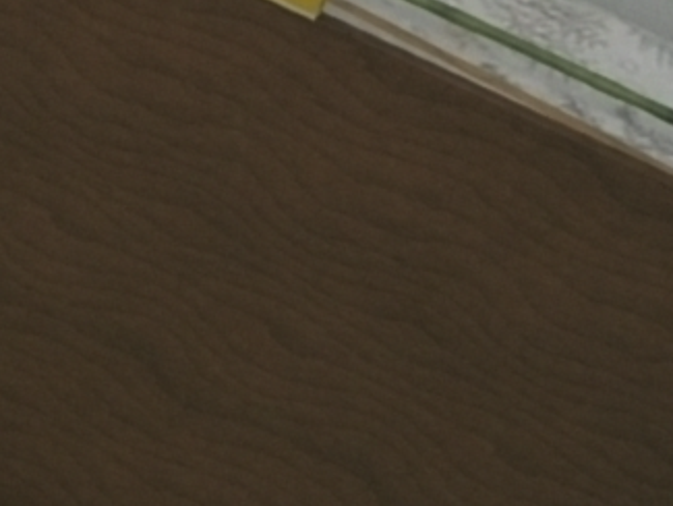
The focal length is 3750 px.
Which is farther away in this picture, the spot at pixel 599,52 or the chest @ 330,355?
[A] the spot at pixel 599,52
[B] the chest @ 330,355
A
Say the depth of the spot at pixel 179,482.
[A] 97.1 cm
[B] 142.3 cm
A
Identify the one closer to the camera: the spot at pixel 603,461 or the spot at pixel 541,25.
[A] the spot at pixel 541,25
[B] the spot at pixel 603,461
B
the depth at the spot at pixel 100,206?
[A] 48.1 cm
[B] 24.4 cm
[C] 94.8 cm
C
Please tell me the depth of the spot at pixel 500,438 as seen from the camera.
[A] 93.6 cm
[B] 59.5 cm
A
